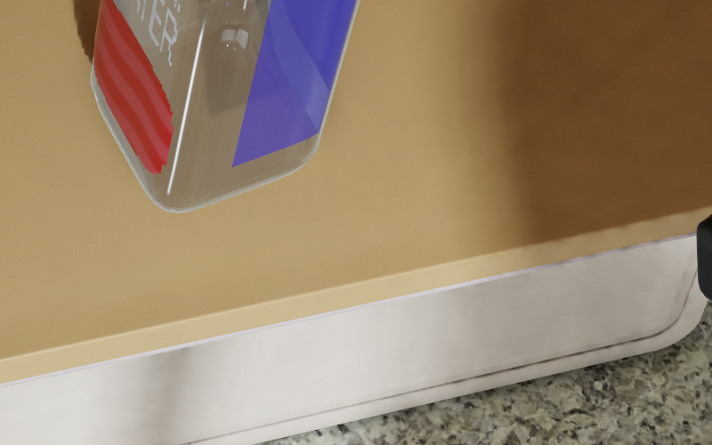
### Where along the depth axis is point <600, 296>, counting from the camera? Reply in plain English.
About 4.9 feet from the camera.

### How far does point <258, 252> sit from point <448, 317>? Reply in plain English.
Roughly 2.0 feet.

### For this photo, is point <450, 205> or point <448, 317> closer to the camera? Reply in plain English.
That's point <450, 205>.

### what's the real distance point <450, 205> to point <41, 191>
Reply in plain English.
Just about 0.4 feet.

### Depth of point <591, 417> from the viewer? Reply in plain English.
Close to 5.1 feet.

